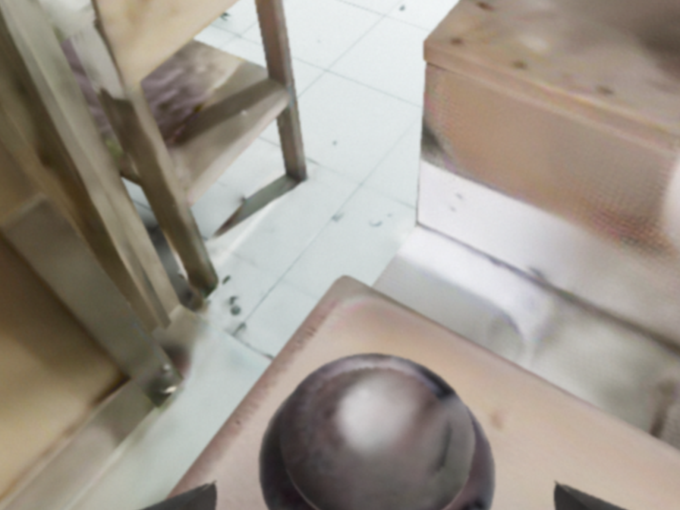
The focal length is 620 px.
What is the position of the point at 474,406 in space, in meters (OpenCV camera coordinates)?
(0.046, 0.052, 0.213)

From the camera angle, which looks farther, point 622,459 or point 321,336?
point 321,336

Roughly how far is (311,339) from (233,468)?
2.02 inches

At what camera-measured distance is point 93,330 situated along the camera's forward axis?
3.665ft

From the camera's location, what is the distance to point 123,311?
1.163 m

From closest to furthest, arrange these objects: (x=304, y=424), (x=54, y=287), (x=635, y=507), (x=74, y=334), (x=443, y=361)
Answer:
(x=304, y=424), (x=635, y=507), (x=443, y=361), (x=54, y=287), (x=74, y=334)

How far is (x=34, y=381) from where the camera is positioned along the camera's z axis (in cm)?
109.2

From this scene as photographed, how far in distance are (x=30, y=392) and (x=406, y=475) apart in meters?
1.128

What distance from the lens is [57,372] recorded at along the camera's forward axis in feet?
3.692

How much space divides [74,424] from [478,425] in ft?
4.009

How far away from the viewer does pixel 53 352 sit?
1099 mm

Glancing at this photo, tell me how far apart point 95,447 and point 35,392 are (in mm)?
210

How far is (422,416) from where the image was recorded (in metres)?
0.123

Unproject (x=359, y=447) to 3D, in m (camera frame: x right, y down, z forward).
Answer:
(0.004, 0.037, 0.120)

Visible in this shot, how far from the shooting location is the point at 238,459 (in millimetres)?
207

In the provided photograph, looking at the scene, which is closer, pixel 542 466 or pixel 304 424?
pixel 304 424

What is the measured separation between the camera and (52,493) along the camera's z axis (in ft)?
3.966
